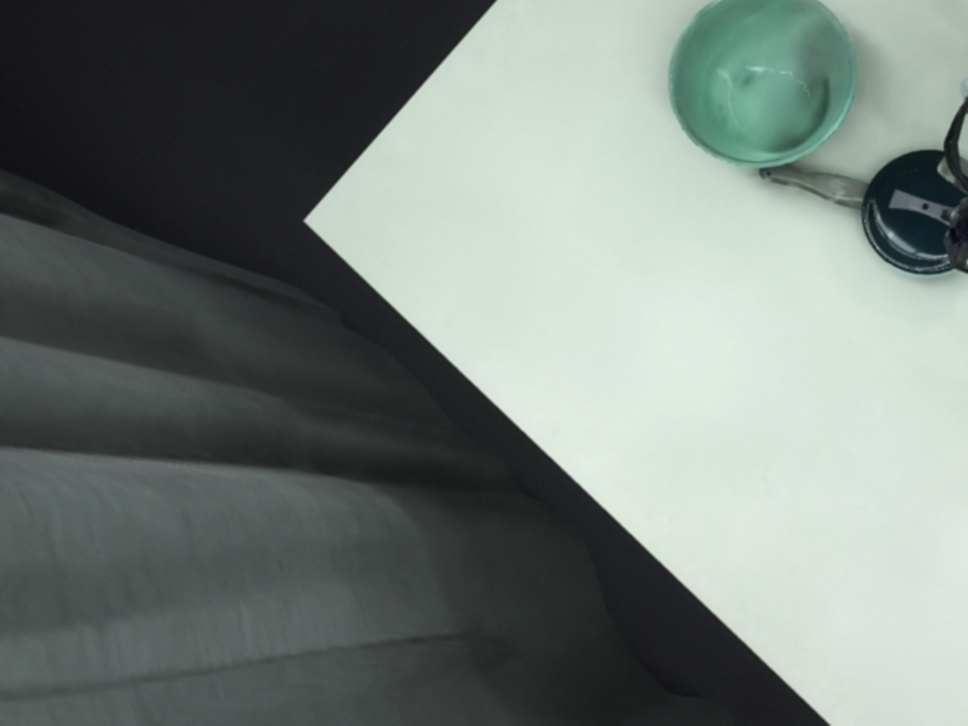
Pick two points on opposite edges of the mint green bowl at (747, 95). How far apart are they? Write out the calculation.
Actual size ≈ 16.7 cm
Opposite edges: (668, 76), (856, 76)
Size in the image = 856 − 668 = 188 px
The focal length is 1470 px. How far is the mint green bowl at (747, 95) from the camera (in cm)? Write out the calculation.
Distance from the camera = focal length × actual size / size in the image = 1470 × 16.7 / 188 = 130.6 cm
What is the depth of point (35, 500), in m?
0.900
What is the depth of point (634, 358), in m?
1.361
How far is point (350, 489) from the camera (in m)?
1.421
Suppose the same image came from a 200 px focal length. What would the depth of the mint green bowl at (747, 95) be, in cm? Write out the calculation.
Distance from the camera = focal length × actual size / size in the image = 200 × 16.7 / 188 = 17.8 cm
